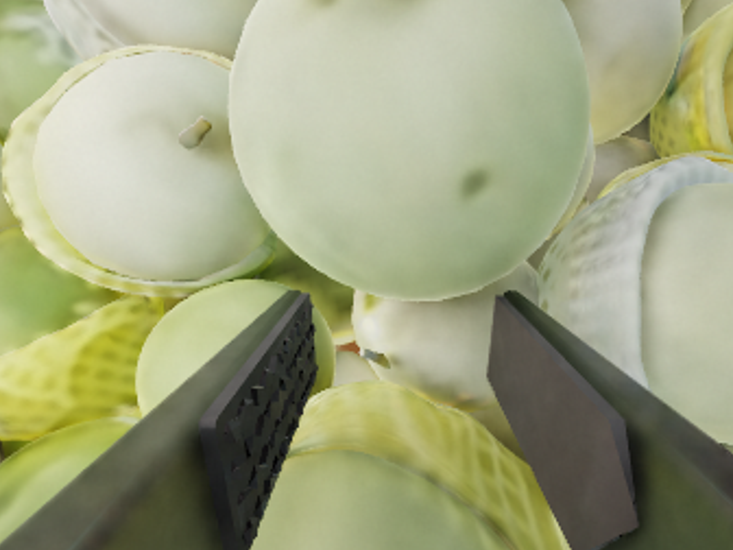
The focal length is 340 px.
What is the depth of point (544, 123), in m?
0.07
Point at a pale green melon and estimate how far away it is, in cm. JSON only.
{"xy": [417, 36], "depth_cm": 5.8}
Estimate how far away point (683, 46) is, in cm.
18.1
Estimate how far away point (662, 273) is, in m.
0.09
